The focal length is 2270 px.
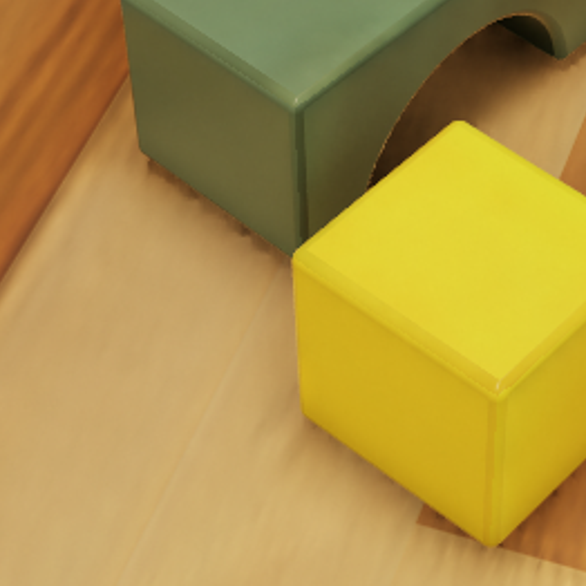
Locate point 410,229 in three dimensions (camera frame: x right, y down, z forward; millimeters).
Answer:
(13, -7, 246)

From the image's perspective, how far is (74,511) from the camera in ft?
0.852

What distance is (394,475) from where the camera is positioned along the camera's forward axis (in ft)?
0.846

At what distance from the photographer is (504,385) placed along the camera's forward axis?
0.761ft

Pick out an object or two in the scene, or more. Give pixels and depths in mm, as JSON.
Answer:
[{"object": "yellow cube", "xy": [443, 329], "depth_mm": 237}]

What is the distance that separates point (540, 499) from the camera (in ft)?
0.837

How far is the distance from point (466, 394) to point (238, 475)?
0.037 m

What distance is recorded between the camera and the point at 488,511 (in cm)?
24.7

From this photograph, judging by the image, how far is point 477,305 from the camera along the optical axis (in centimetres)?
23.9

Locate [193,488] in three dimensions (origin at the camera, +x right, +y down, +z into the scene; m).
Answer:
(-0.011, 0.022, 0.261)

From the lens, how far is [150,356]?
0.898 ft

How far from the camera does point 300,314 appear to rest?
0.251 m

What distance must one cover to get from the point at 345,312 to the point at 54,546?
0.044 metres

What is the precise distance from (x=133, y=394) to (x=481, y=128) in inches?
2.40
